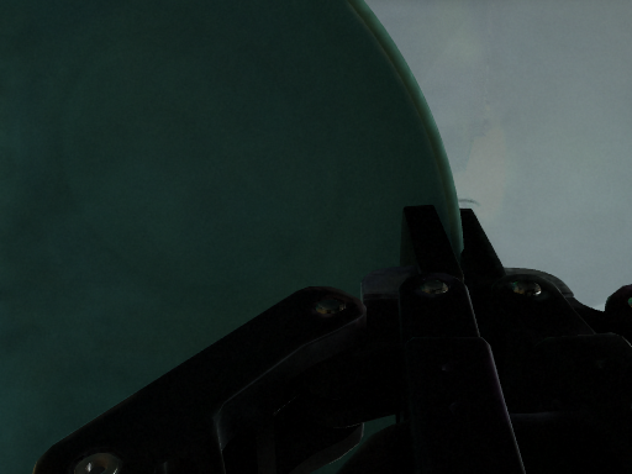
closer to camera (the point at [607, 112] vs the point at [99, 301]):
The point at [99, 301]
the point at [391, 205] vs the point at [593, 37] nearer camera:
The point at [391, 205]
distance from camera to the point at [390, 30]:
1.152 meters
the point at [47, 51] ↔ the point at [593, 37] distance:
1.177 meters
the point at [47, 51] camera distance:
0.217 meters
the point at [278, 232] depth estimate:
0.228 meters
